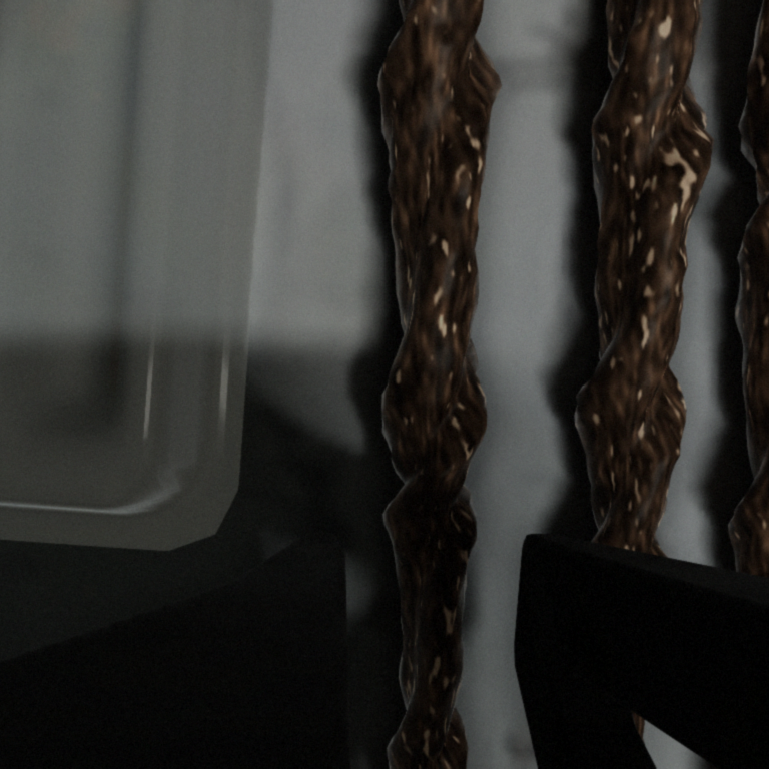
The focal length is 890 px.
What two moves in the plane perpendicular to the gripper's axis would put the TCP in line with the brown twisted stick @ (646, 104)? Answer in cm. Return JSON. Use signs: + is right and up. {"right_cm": 2.1, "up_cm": 4.6}
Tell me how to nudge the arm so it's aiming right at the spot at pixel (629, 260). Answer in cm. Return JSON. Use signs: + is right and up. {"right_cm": 2.1, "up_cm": 3.1}
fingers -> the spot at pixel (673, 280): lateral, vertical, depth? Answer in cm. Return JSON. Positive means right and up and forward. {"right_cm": 2.4, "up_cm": 3.0, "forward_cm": 0.8}
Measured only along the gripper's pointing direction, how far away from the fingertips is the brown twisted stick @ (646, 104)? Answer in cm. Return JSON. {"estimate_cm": 1.3}
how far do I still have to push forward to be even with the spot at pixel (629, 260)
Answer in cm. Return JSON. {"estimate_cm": 1.1}
